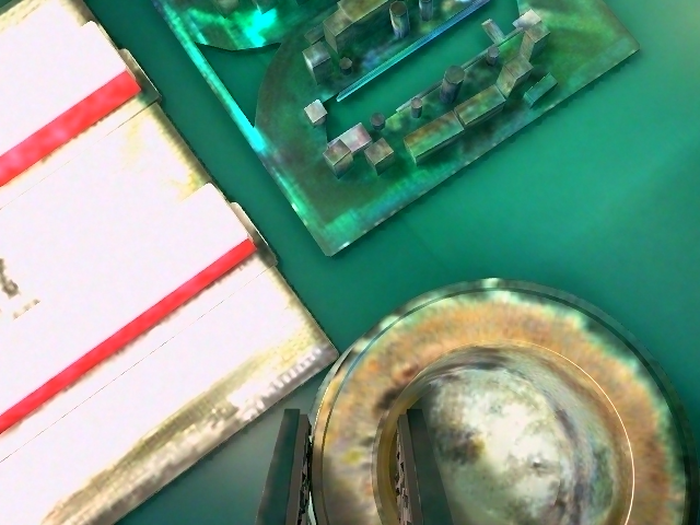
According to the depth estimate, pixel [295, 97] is 11.3 inches from the camera.
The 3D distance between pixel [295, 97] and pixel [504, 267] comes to 4.3 inches.
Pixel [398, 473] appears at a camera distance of 7.0 inches.
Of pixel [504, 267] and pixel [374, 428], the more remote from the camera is pixel [504, 267].
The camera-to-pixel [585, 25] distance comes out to 11.3 inches.
